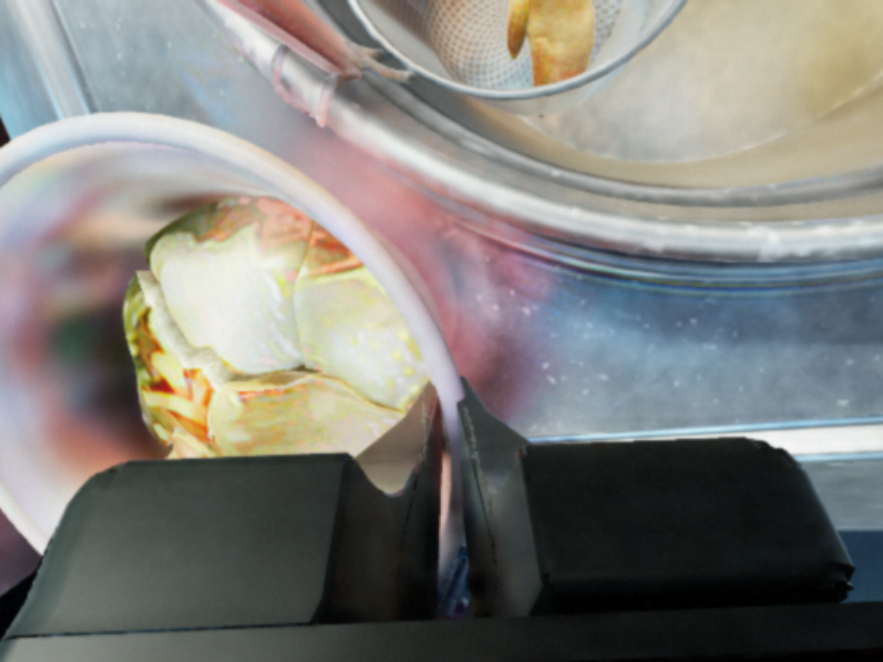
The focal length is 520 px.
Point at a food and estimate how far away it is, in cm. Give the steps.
Position in the image: (227, 245)
Opposite edges: (220, 360), (231, 197)
Span in the image = sqrt((231 - 220)^2 + (360 - 197)^2) = 163 px
True span: about 5.2 cm
Distance = focal length * true span / span in the image = 520 * 5.2 / 163 = 16.6 cm
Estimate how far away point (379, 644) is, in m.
0.029
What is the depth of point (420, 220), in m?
0.205
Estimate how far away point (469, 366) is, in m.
0.221
